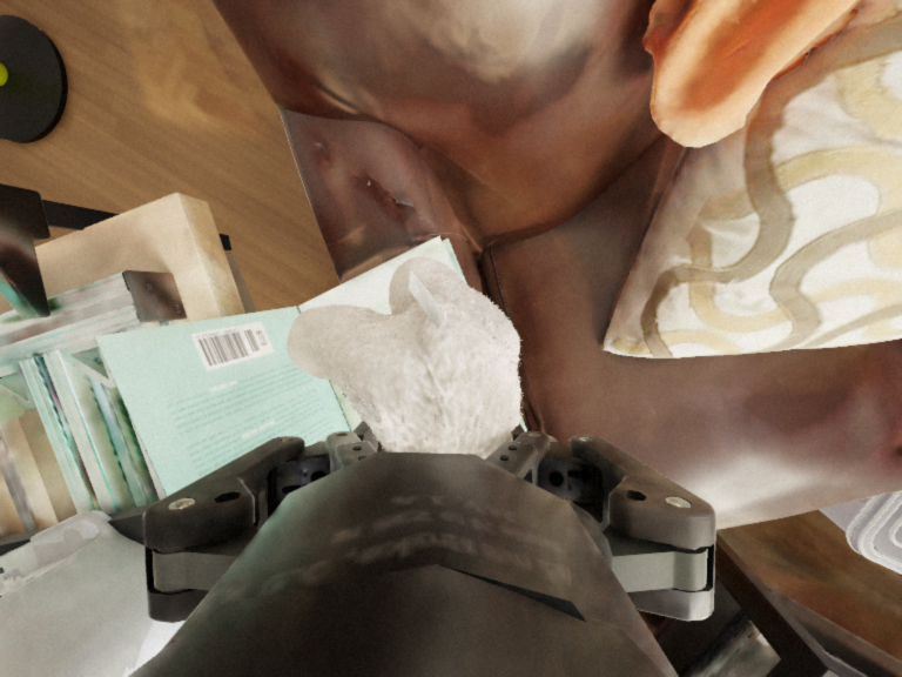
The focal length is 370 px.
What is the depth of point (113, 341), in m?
0.22
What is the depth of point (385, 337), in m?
0.16
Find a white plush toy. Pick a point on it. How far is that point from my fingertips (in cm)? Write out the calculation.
Where the fingertips would meet: pixel (441, 430), depth ~ 19.6 cm
White plush toy: pixel (406, 368), depth ~ 14.4 cm
Ahead = object depth - fingertip depth = 14.4 - 19.6 = -5.2 cm
Right of the fingertips ~ -1.2 cm
Down from the fingertips ~ -3.7 cm
Total distance = sqrt(ahead**2 + right**2 + down**2) = sqrt((-5.2)**2 + (-1.2)**2 + (-3.7)**2) = 6.5 cm
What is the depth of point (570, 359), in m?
0.51
